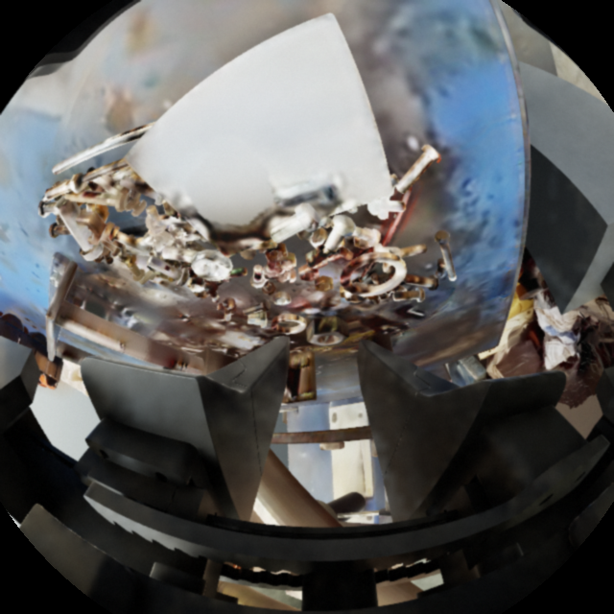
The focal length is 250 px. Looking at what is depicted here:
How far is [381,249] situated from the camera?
0.076m

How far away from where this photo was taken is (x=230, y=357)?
0.146m

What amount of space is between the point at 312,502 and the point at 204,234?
110 millimetres

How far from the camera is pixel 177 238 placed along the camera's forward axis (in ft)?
0.216

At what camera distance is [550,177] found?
0.325 ft

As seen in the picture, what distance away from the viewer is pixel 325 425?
1.180 ft

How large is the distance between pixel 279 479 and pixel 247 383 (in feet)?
0.226

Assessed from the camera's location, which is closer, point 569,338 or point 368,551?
point 368,551

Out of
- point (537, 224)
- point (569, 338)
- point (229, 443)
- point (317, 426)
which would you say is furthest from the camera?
point (569, 338)

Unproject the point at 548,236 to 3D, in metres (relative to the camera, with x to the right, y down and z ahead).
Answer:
(0.211, -0.062, 0.140)

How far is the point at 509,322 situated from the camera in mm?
863

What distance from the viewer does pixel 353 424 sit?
0.332 metres

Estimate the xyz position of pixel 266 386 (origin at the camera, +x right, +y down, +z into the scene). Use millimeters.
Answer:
(-11, 22, 67)

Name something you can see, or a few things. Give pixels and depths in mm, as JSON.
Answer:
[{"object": "metal hardware", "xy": [64, 210], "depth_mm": 43}]

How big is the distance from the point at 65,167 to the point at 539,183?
0.266m

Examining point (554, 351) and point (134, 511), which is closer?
point (134, 511)

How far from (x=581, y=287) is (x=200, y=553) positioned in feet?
0.842

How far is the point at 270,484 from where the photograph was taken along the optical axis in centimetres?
8.6
